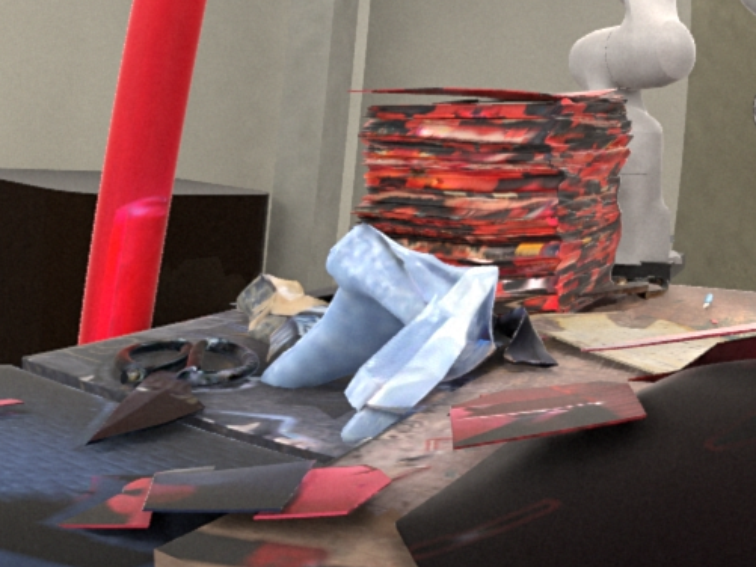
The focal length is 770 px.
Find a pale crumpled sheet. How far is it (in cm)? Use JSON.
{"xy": [400, 337], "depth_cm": 49.0}
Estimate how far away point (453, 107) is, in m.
0.83
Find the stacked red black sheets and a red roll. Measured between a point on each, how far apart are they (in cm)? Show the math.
Stacked red black sheets: pixel (519, 154), depth ≈ 76.5 cm
Red roll: pixel (130, 249), depth ≈ 79.6 cm
Difference across the image ≈ 41.8 cm
Depth difference = 79.6 − 76.5 = 3.1 cm
Distance = √(difference across the image² + depth difference²) = √(41.8² + 3.1²) = 41.9 cm
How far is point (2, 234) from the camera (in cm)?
170.3
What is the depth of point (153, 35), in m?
0.78
